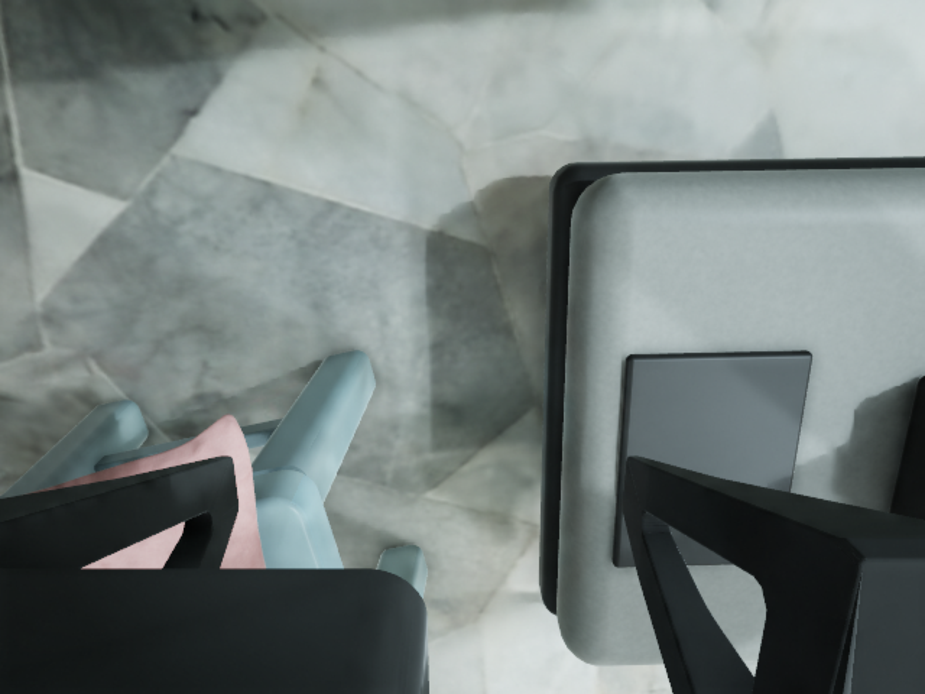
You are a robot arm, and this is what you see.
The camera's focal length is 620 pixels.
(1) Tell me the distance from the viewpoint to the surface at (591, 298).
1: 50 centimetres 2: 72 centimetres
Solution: 1
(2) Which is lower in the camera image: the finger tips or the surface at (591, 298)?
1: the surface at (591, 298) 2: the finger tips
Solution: 2
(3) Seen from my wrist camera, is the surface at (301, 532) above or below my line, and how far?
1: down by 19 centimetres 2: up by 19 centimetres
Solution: 1
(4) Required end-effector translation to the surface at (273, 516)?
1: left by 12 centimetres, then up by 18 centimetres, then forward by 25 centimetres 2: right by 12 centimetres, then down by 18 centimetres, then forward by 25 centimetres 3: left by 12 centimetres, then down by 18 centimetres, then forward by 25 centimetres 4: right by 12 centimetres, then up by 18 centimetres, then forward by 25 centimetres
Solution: 3
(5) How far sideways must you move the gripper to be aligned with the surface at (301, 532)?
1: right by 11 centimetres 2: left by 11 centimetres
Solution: 2
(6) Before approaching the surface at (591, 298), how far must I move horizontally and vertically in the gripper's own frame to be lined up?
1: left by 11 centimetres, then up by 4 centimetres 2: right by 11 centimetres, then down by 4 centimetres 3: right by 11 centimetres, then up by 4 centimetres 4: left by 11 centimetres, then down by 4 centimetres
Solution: 2
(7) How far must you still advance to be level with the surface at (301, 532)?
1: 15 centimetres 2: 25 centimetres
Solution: 2
